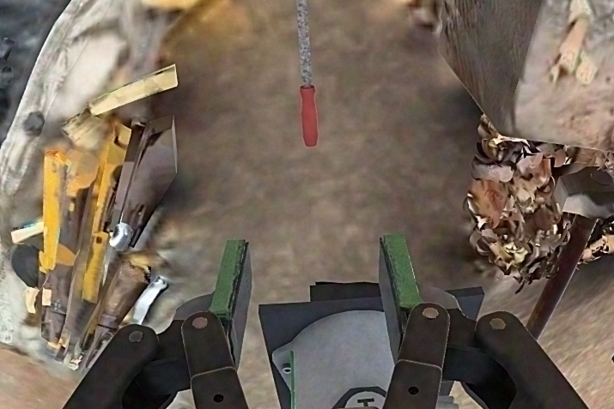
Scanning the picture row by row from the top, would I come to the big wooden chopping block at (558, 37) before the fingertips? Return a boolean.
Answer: true
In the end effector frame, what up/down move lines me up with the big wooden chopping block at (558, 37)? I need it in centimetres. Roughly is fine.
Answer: 8 up
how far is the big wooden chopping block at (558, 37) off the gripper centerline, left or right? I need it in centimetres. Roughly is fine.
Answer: 16 right
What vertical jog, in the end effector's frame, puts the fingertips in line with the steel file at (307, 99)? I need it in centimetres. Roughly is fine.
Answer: 2 down
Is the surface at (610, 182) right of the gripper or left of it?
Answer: right
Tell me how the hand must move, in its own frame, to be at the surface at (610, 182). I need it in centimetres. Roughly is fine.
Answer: 32 right, 8 down, 22 forward
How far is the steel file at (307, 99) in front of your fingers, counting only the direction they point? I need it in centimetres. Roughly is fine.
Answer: 27
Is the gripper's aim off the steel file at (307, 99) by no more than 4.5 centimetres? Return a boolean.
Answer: true
